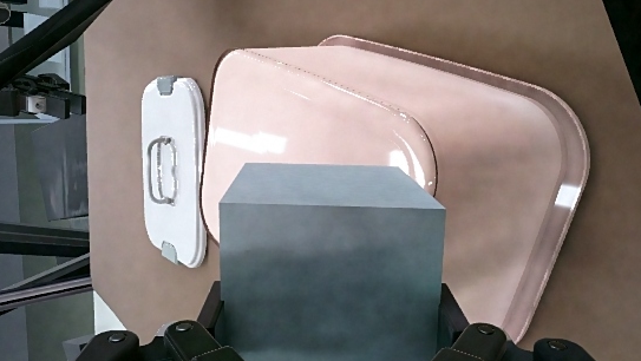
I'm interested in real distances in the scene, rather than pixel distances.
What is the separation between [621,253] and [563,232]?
0.121ft

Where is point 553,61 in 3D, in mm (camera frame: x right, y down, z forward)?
(170, -87, 361)

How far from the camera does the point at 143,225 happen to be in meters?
1.032

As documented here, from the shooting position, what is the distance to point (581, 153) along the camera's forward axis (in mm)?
349

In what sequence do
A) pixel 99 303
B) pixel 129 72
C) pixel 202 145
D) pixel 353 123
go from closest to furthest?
pixel 353 123 < pixel 202 145 < pixel 129 72 < pixel 99 303

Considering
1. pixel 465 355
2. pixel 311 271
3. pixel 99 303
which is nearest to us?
pixel 465 355

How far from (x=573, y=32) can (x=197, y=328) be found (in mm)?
331

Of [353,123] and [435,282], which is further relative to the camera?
[353,123]

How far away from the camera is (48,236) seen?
69.17 inches

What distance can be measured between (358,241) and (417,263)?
0.022 metres

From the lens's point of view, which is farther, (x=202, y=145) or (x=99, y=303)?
(x=99, y=303)

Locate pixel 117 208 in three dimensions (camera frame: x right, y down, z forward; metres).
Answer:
(-0.485, 0.066, 1.155)

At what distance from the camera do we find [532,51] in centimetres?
37.1

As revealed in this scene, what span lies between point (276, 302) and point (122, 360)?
0.184 feet

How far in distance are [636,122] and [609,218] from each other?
0.222 ft

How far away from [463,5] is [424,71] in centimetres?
6.4

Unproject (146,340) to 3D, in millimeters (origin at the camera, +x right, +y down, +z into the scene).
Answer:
(-384, 353, 1075)

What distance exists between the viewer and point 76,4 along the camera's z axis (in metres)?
0.106

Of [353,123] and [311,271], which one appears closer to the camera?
[311,271]

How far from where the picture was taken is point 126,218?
1.109 meters

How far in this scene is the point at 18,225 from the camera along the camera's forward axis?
1.757 meters

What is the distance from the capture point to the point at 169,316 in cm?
96.5

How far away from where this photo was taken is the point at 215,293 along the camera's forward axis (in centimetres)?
17.8
